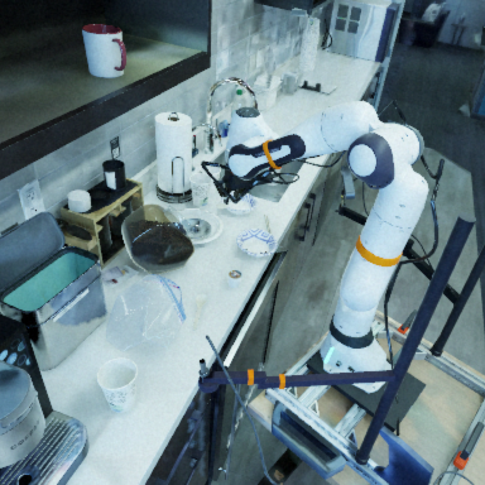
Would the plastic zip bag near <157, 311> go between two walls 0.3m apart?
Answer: Yep.
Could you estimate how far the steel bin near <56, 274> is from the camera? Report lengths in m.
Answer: The depth is 1.18m.
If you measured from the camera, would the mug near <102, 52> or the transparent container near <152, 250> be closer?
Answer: Going with the mug.
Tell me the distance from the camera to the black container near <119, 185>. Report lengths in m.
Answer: About 1.47m from the camera.
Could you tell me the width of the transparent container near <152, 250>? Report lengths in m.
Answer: Around 0.23m, I'd say.
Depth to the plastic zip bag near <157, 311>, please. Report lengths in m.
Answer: The depth is 1.23m.
